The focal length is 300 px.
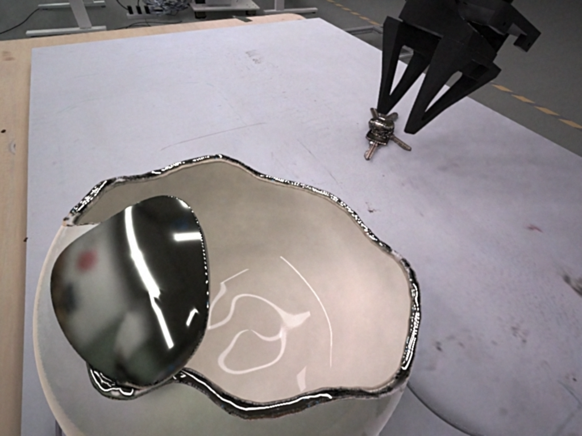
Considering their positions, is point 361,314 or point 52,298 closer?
point 52,298

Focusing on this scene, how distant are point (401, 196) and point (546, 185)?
147mm

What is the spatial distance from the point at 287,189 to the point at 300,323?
75 millimetres

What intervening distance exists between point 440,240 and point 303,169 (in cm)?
13.3

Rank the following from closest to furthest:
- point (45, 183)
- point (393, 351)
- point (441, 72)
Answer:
point (393, 351) → point (441, 72) → point (45, 183)

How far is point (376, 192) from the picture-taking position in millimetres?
268

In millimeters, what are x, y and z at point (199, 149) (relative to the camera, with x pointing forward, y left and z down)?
(298, 92, -69)

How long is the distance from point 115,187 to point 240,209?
74 mm

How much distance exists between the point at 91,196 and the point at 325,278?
0.395 feet

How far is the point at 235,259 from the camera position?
7.25 inches

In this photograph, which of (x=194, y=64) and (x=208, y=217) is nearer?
(x=208, y=217)

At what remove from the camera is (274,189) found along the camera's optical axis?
170 millimetres

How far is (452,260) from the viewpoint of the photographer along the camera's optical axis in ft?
0.73

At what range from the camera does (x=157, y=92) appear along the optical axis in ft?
1.22

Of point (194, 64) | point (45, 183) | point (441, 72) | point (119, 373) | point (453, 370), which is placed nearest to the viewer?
point (119, 373)

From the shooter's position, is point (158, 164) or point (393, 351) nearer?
point (393, 351)

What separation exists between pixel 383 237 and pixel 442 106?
13.0 centimetres

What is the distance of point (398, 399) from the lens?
0.08 meters

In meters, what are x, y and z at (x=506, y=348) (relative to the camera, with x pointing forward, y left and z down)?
(0.180, -0.130, 0.079)

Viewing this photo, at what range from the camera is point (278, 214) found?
0.592 feet

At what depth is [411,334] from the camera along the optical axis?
91 millimetres

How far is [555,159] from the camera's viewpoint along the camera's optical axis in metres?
0.32

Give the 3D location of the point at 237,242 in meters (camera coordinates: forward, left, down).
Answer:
(0.185, 0.033, 0.015)
